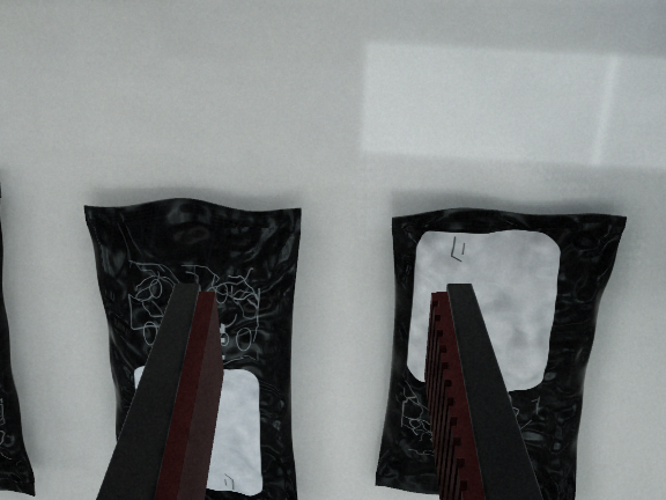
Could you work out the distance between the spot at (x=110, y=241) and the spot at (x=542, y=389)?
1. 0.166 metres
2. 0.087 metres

1.

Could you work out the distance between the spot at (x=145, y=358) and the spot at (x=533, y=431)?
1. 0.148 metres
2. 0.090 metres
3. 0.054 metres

1.

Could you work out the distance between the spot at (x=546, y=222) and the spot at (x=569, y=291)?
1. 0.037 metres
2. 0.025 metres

2.

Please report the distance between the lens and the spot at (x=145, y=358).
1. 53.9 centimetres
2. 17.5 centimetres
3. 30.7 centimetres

3.

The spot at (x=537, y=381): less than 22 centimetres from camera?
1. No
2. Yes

1.

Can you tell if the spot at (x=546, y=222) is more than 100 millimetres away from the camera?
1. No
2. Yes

2.

